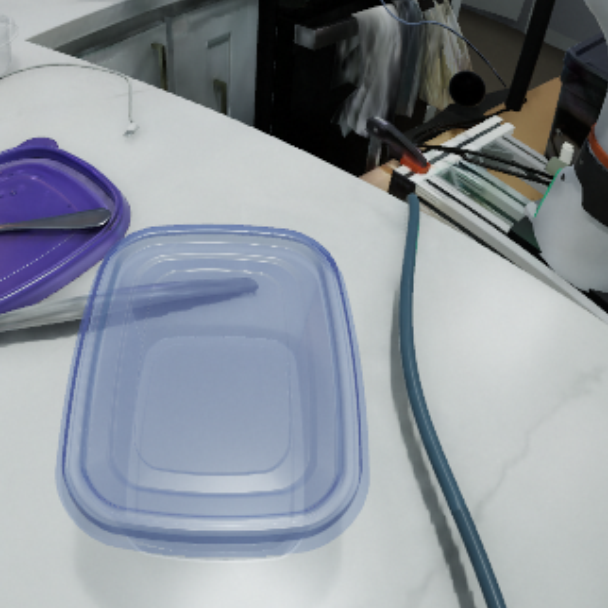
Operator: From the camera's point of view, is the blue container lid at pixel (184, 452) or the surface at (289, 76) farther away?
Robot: The surface at (289, 76).
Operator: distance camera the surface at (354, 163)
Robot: 150.8 centimeters.
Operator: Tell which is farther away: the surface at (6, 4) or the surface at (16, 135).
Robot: The surface at (6, 4).
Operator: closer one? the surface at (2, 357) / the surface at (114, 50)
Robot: The surface at (2, 357).
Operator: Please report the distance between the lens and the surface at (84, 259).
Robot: 34.7 centimeters.
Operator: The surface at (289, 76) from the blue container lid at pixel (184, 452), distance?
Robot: 98.7 centimeters.
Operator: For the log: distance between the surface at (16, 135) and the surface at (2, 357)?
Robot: 25.3 centimeters.
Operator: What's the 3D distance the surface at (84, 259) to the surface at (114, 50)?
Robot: 55.6 centimeters.
